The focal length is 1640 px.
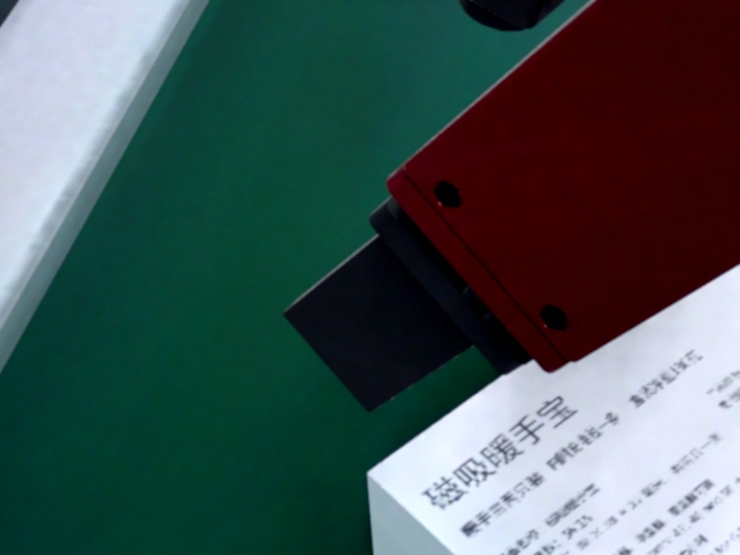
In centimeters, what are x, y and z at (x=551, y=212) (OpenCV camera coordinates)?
(2.8, -1.0, 25.6)

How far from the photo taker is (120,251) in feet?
1.495

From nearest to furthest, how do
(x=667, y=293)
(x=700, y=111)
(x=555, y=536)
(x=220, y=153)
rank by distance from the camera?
1. (x=700, y=111)
2. (x=667, y=293)
3. (x=555, y=536)
4. (x=220, y=153)

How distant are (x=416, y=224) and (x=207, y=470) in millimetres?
138

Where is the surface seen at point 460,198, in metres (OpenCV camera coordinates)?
(0.015, -0.013, 0.267)

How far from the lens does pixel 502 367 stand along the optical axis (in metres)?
0.289

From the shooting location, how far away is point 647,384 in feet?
1.178

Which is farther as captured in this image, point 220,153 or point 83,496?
point 220,153

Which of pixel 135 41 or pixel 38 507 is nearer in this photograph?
pixel 38 507

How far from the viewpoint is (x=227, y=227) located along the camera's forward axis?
1.509 feet

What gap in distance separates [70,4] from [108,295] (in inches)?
4.66

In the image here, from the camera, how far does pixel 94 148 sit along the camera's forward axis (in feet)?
1.539

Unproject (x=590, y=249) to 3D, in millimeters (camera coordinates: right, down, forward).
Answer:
(34, -4, 256)

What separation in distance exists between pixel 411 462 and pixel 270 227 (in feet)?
0.423

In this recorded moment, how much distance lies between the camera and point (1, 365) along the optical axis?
42.7cm

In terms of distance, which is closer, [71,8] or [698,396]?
[698,396]

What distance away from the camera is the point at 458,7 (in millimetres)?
523

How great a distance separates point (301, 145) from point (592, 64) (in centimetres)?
25.0

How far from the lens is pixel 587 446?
348 millimetres

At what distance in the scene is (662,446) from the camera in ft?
1.139

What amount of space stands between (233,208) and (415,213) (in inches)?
7.78

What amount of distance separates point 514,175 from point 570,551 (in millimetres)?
104

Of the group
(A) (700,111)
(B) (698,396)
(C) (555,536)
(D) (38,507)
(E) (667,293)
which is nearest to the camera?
(A) (700,111)
